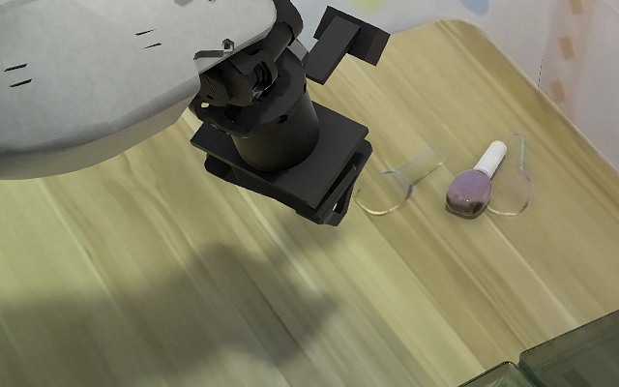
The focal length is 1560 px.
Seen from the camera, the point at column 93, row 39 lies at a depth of 0.87 m.
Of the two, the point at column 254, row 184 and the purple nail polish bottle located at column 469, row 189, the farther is the purple nail polish bottle located at column 469, row 189.
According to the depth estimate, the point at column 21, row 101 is 0.85 m from the camera.
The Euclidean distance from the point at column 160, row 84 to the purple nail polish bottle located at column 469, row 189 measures 0.46 m.
